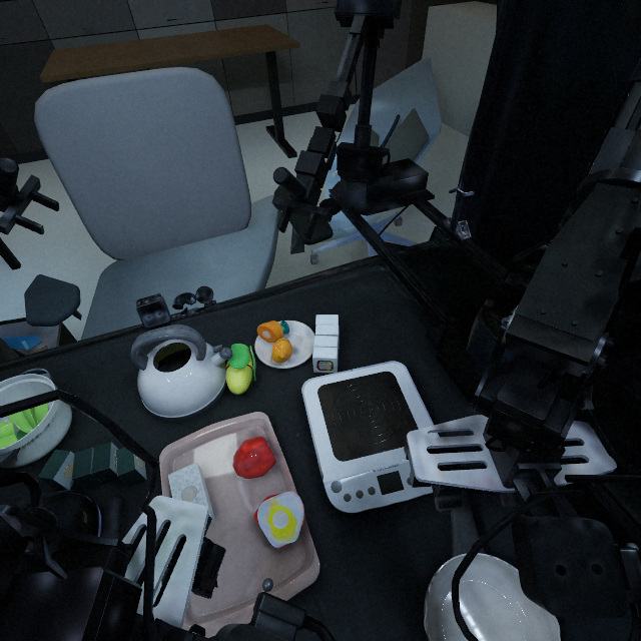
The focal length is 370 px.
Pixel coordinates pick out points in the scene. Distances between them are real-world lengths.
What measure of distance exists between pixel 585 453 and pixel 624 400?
1.077 ft

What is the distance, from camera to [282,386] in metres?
0.566

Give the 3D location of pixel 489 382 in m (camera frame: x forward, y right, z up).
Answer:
(0.256, 0.116, -0.042)

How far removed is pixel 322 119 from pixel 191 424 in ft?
1.704

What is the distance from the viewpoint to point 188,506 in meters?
0.250

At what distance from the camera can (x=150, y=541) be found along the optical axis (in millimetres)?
191

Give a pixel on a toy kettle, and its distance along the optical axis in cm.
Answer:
(176, 377), 50.4 cm

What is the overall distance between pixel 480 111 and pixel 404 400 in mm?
503

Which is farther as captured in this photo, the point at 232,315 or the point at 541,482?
the point at 232,315

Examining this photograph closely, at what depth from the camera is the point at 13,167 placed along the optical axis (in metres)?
0.499

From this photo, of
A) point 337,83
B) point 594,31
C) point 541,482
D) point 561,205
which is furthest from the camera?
point 337,83

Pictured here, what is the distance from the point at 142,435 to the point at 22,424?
0.155m

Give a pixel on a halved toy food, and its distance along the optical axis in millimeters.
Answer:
(273, 516), 413 millimeters

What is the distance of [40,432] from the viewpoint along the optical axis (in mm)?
474

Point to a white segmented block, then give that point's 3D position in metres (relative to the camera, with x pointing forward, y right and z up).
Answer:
[328,357], at (0.552, 0.011, -0.054)

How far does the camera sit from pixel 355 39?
627 mm

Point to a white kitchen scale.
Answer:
[360,440]

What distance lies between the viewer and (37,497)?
162 mm

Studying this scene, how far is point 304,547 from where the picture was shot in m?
0.414

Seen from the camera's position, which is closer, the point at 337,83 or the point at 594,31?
the point at 594,31

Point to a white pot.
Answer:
[18,450]

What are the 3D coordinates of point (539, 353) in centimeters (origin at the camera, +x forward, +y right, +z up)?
(22.3, 13.1, -1.9)
